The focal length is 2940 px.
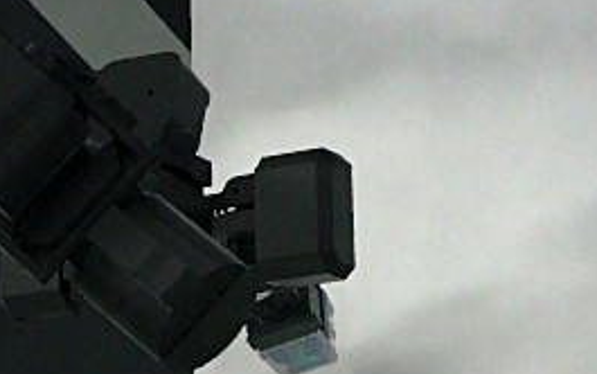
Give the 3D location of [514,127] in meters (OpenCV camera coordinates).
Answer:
(0.118, -0.033, 1.601)

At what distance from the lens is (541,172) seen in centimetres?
157.3

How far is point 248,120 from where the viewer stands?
1.707 metres

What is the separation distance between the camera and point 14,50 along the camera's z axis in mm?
1270

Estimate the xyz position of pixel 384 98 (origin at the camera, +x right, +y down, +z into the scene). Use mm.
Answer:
(48, -50, 1663)

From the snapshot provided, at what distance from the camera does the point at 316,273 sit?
138.7 centimetres

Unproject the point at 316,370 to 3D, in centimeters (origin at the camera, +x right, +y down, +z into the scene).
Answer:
(1.0, 9.8, 157.5)

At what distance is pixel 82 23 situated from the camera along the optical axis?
309.8 centimetres

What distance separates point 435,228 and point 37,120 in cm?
37.5

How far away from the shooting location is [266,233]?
1.394m

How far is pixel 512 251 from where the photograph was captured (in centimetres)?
155.3

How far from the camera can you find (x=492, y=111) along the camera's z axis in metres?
1.616

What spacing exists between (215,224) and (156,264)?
0.466 ft

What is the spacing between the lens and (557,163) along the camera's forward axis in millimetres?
1571

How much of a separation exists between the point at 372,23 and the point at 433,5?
0.129ft
